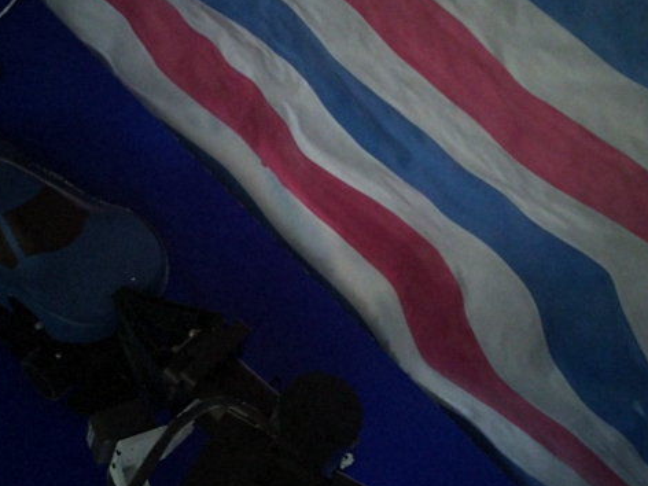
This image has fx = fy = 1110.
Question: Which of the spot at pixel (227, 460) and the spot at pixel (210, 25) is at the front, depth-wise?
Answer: the spot at pixel (227, 460)

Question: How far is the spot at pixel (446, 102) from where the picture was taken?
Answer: Its depth is about 785 millimetres.

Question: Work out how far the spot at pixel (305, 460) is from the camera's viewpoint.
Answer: The camera is 707 millimetres from the spot at pixel (305, 460).

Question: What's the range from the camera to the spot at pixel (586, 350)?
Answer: That's 806 millimetres.

